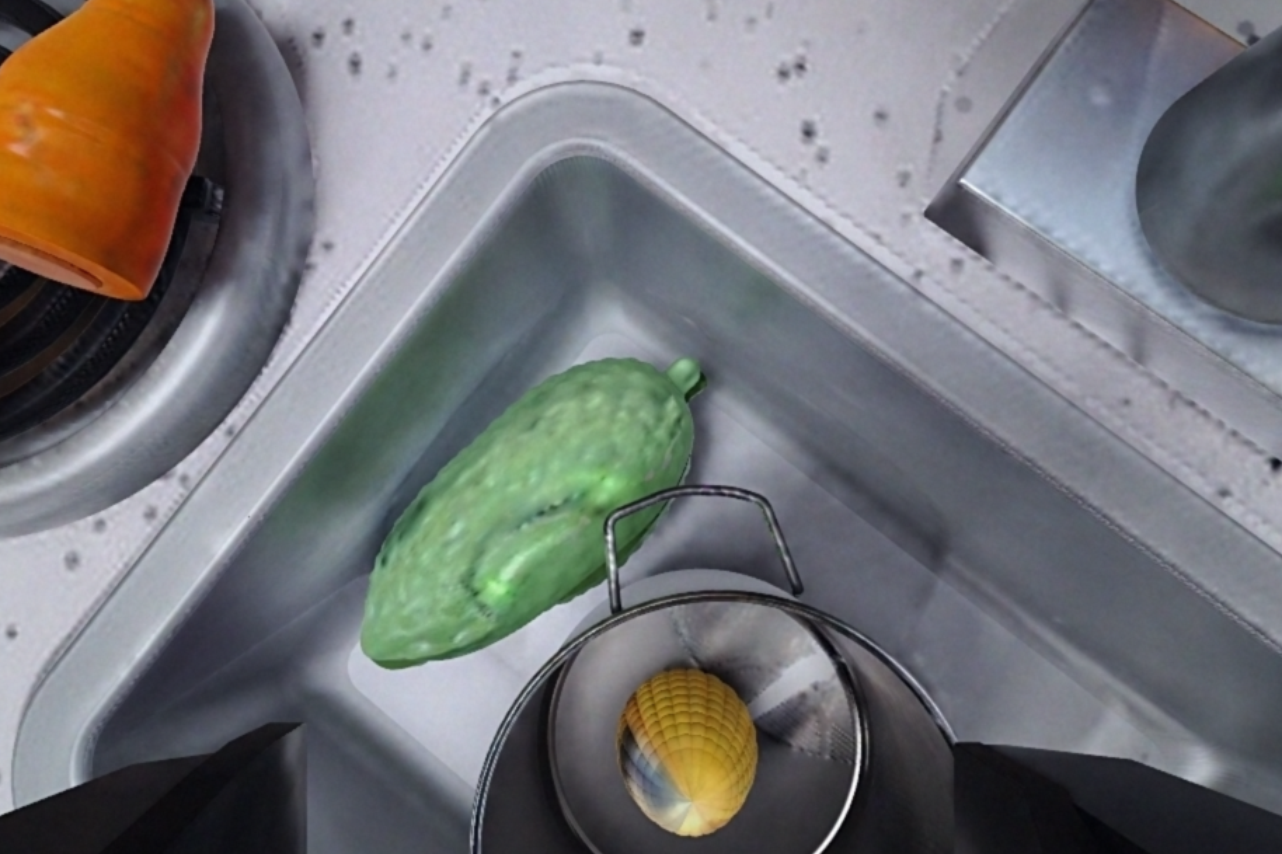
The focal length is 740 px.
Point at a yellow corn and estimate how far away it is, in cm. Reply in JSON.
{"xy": [700, 718], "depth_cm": 17.4}
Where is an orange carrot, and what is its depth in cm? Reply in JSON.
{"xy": [84, 149], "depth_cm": 11.0}
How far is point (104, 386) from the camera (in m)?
0.15
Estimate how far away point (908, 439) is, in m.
0.17
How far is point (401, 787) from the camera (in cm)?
20.1
